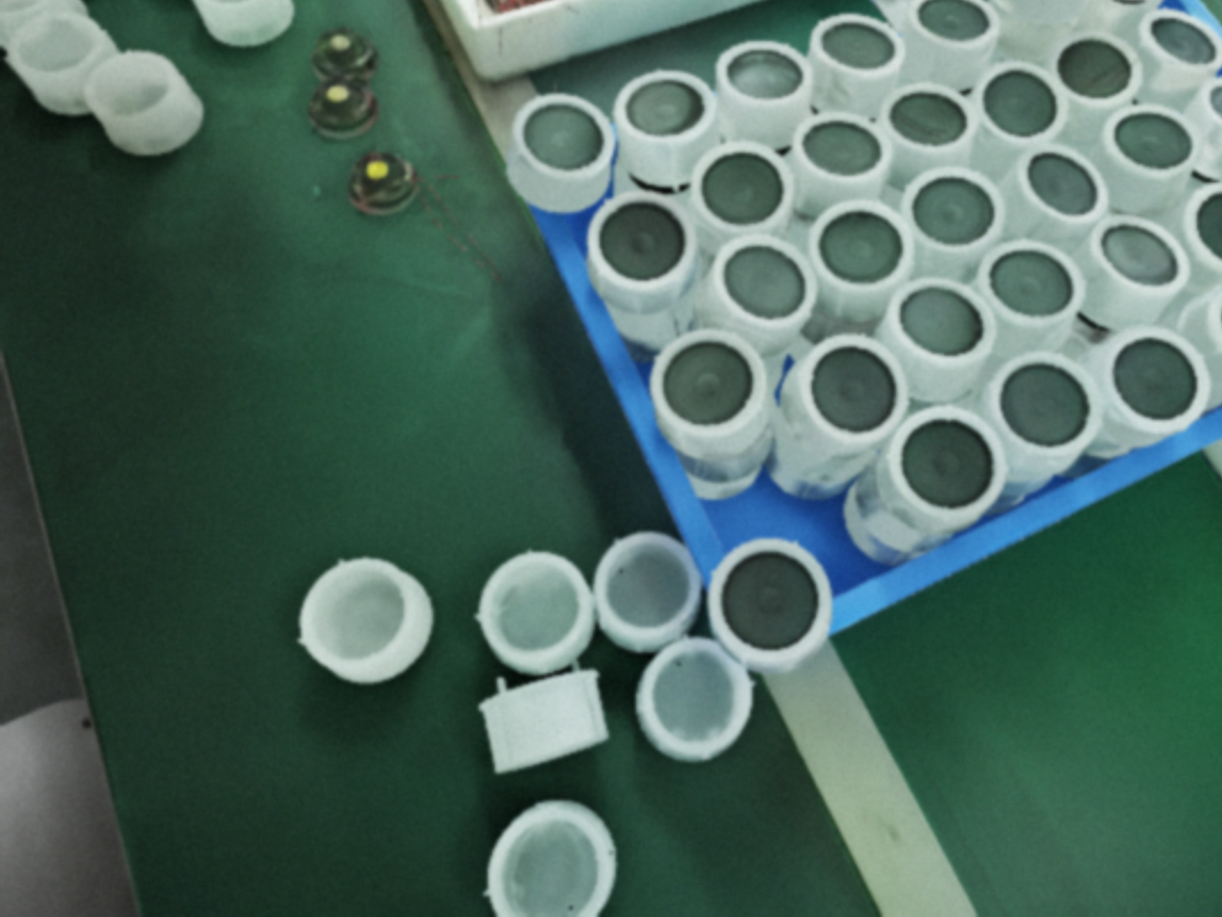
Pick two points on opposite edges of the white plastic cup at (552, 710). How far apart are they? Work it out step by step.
Physical span: about 6.1 cm
Opposite edges: (488, 729), (599, 698)
Apparent span = sqrt((599 - 488)^2 + (729 - 698)^2) = 115 px
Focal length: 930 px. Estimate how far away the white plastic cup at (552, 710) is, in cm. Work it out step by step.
Depth = focal length * physical span / apparent span = 930 * 6.1 / 115 = 49.3 cm
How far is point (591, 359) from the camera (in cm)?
64.8
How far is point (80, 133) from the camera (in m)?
0.681
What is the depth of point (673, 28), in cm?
77.8
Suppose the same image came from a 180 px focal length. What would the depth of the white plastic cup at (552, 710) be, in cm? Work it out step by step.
Depth = focal length * physical span / apparent span = 180 * 6.1 / 115 = 9.5 cm
